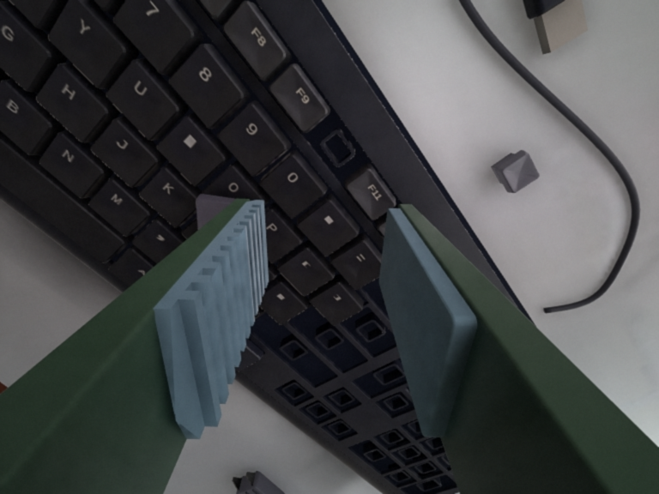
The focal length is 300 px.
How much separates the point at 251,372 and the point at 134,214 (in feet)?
0.304

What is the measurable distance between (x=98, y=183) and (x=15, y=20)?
0.157ft

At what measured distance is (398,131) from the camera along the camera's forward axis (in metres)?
0.096

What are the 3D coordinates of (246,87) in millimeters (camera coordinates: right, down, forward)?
(-27, -53, 99)

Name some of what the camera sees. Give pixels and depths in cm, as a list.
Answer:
- keycap [516,164]: 11.3 cm

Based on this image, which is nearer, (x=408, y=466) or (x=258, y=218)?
(x=258, y=218)

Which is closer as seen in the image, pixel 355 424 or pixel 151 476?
pixel 151 476

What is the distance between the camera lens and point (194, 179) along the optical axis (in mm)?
103

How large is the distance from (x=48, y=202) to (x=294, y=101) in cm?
9.9

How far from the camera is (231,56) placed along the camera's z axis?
0.089 m

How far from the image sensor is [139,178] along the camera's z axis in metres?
0.104

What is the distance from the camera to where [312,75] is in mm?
90

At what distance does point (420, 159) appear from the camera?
10.2 cm

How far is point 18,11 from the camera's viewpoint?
8.7 centimetres

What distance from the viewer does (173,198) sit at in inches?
4.23

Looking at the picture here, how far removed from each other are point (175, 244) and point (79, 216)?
36 millimetres

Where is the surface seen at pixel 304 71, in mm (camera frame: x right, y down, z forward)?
(-8, -56, 96)
